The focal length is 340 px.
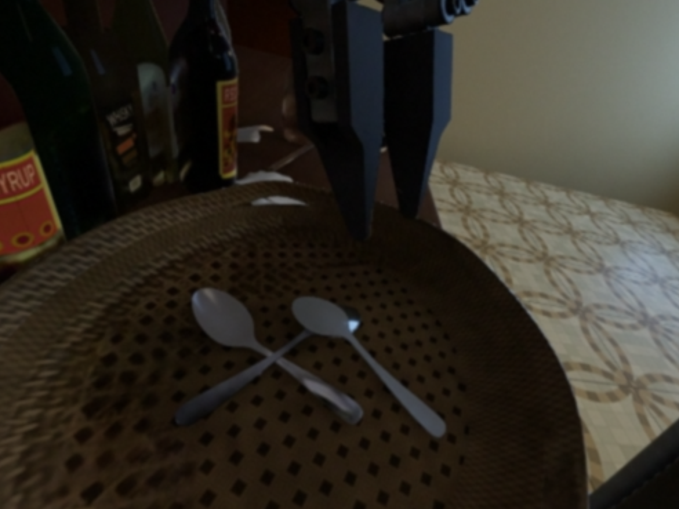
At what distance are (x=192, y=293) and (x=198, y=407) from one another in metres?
0.126

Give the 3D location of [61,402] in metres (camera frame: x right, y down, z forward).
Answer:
(-0.194, 0.103, 0.276)

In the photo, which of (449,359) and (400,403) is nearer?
(400,403)

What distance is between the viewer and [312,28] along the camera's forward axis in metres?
0.074

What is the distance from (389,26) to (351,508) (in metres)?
0.295

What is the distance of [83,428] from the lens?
271 millimetres

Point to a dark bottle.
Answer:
[214, 126]

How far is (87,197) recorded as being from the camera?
366 mm

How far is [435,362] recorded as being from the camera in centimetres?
35.8

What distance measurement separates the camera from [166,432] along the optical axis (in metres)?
0.277

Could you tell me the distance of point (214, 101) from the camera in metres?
0.436

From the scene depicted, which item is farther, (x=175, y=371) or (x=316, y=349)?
(x=316, y=349)

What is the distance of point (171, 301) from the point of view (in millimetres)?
366

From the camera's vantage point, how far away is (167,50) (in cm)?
42.7

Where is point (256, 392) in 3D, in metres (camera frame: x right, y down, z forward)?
(-0.066, 0.116, 0.308)

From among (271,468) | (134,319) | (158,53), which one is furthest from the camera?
(158,53)

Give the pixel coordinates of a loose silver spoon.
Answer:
(320, 317)

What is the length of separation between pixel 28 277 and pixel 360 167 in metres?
0.330

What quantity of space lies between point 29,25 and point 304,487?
402 millimetres
